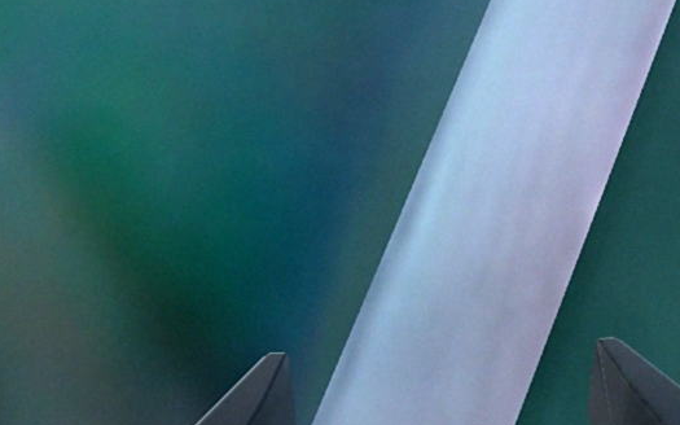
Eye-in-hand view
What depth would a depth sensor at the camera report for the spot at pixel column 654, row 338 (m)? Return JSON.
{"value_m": 0.164}

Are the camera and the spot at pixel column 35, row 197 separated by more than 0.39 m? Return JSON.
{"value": false}

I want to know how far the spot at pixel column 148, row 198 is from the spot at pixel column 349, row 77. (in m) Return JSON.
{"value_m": 0.053}

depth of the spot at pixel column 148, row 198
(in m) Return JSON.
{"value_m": 0.179}

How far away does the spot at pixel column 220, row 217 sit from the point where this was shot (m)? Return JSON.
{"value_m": 0.176}

